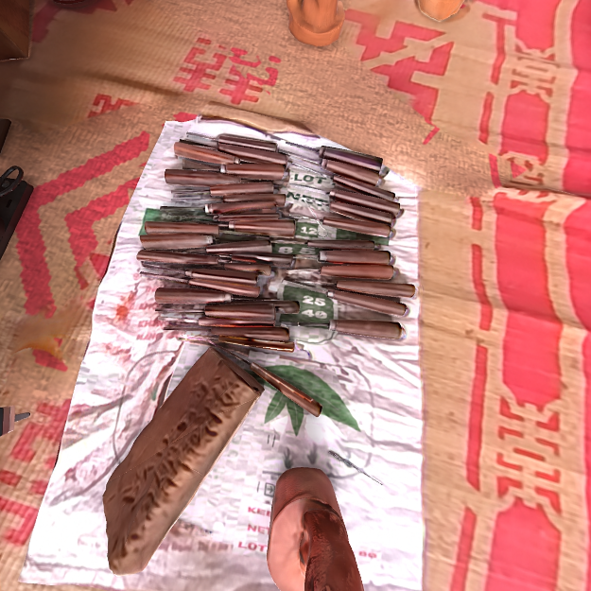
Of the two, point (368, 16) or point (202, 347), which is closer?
point (202, 347)

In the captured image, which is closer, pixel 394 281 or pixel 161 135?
pixel 394 281

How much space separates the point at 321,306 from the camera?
0.357m

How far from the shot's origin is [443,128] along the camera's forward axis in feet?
1.478

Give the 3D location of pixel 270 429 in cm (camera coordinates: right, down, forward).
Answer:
(-3.3, 18.2, 31.9)

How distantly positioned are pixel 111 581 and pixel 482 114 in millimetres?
913

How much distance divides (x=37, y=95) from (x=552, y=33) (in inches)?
41.66

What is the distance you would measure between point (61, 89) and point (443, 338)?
0.801 m

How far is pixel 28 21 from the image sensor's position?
0.462m

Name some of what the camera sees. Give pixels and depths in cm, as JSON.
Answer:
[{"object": "reddish brown figurine", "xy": [310, 547], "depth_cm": 20.5}, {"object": "brown block", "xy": [198, 425], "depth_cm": 26.7}, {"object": "chisel", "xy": [323, 256], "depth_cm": 35.9}]

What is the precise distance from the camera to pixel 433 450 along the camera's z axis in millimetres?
323

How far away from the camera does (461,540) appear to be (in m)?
0.303

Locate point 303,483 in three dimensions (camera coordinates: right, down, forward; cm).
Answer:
(0.8, 21.1, 26.5)

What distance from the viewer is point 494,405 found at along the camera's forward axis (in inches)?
13.48

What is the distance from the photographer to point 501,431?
334 mm

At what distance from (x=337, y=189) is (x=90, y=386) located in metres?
0.474

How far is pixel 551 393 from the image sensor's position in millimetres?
349

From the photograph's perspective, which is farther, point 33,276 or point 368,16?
point 368,16
